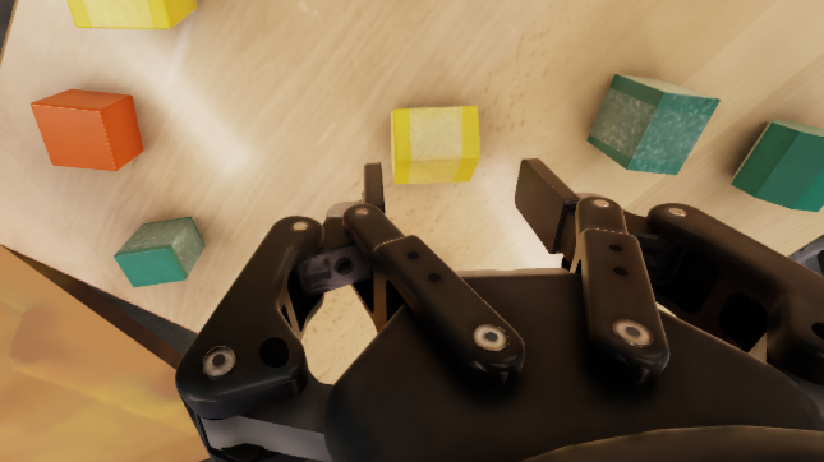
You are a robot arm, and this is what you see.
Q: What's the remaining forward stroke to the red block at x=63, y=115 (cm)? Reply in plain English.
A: 3.0 centimetres along the approach axis.
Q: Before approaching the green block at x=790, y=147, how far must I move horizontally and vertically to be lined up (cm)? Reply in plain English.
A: Jog 17.8 centimetres right and 0.2 centimetres up.
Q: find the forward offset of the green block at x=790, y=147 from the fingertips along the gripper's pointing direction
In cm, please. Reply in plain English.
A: 2.9 centimetres along the approach axis.
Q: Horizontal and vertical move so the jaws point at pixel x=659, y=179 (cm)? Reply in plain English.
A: Shift 14.2 centimetres right and 2.9 centimetres down.
